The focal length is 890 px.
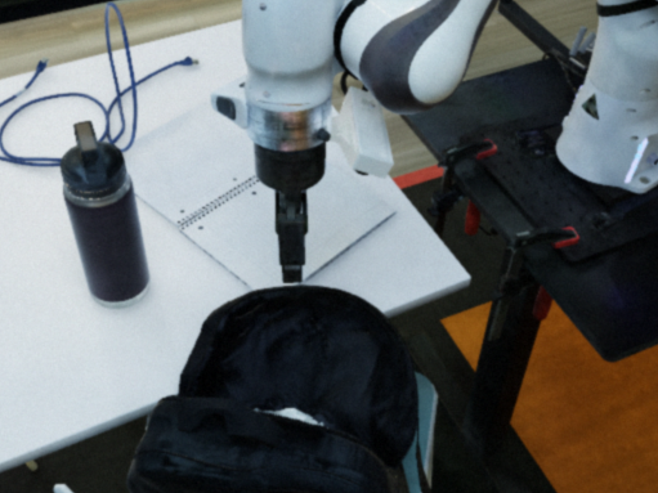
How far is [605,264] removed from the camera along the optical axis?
125.8 centimetres

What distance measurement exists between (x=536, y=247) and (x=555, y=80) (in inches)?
16.65

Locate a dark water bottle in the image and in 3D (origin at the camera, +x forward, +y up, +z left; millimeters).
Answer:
[117,219], at (1106, 34, 264)

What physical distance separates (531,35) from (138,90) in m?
0.72

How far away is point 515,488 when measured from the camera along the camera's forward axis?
178.4 cm

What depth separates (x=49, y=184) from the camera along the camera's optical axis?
1.39 meters

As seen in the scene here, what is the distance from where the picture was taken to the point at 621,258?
126.7cm

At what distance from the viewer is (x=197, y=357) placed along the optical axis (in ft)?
3.70

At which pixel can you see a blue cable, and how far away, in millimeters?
[43,61], 1574 millimeters

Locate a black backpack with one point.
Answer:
[267, 475]

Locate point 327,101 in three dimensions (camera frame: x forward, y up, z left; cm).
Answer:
(86.7, 14.3, 0.1)

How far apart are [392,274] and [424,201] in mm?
1161

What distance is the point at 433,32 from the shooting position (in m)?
0.78

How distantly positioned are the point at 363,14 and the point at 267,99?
121 mm

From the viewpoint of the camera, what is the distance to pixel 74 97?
1.54 metres

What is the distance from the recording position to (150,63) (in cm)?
161.6

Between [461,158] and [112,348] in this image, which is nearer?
[112,348]

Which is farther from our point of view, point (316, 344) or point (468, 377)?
point (468, 377)

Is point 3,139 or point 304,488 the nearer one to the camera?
point 304,488

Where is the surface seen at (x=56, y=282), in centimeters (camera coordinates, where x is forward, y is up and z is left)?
(125.6, -5.1, 38.7)
